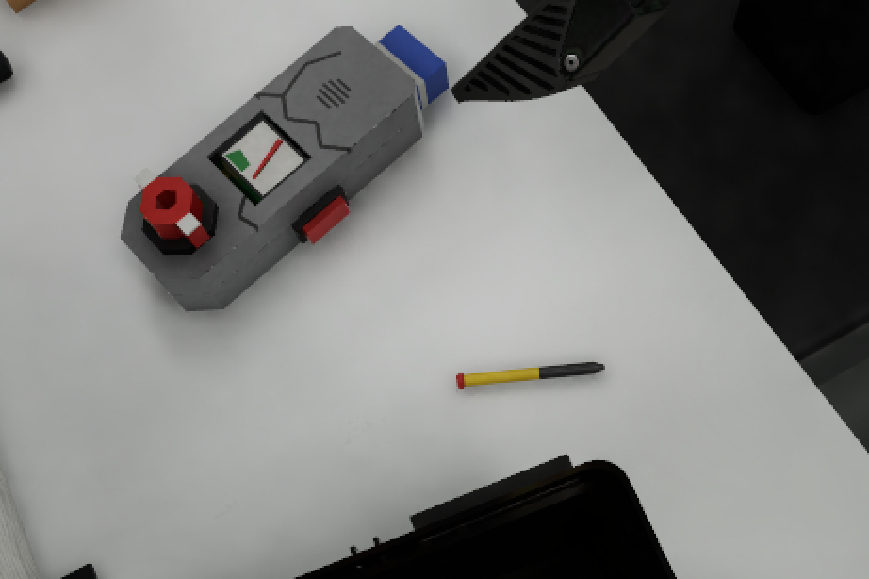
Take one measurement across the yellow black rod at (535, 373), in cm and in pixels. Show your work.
Actual size ≈ 8.2 cm
Endpoints: (456, 381), (604, 367)
Size in the image = √((604 - 456)² + (381 - 367)²) = 149 px
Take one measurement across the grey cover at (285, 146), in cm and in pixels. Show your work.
Actual size ≈ 19.0 cm
Endpoints: (145, 267), (388, 58)
Size in the image = √((388 - 145)² + (267 - 58)²) = 321 px
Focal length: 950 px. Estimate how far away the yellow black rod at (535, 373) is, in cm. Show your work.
Depth = focal length · actual size / size in the image = 950 · 8.2 / 149 = 52.3 cm
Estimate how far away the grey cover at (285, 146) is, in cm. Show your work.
Depth = focal length · actual size / size in the image = 950 · 19.0 / 321 = 56.2 cm
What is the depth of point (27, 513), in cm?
55.6
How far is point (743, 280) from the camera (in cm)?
96.0
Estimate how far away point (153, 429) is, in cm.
56.0
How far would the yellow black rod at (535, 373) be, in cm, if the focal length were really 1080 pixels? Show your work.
Depth = focal length · actual size / size in the image = 1080 · 8.2 / 149 = 59.4 cm
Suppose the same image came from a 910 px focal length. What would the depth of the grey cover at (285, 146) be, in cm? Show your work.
Depth = focal length · actual size / size in the image = 910 · 19.0 / 321 = 53.9 cm
